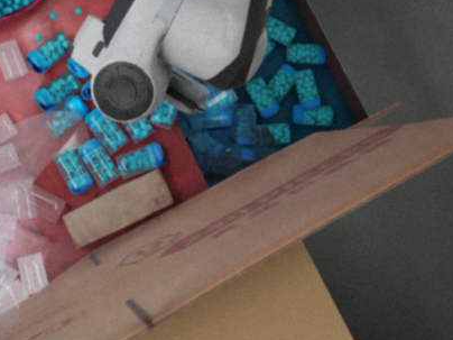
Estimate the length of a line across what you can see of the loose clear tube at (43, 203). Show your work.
True size: about 4.9 cm
Opposite edges: (31, 197), (61, 213)
Size in pixels = sqrt((61 - 31)^2 + (213 - 197)^2) = 34 px
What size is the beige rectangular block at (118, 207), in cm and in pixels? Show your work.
True size: about 15.6 cm
Opposite edges: (69, 233), (166, 184)
Size in pixels = sqrt((166 - 69)^2 + (233 - 184)^2) = 109 px
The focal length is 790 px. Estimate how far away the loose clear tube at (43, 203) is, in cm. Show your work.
Depth = focal length * true size / size in pixels = 790 * 4.9 / 34 = 113.9 cm
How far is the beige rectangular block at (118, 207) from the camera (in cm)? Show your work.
Depth = focal length * true size / size in pixels = 790 * 15.6 / 109 = 113.1 cm
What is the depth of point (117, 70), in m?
0.871
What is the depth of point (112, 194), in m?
1.136
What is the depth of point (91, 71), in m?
1.019
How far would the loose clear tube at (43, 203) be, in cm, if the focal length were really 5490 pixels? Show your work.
Depth = focal length * true size / size in pixels = 5490 * 4.9 / 34 = 791.2 cm
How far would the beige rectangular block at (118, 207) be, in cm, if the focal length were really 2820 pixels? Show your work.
Depth = focal length * true size / size in pixels = 2820 * 15.6 / 109 = 403.6 cm
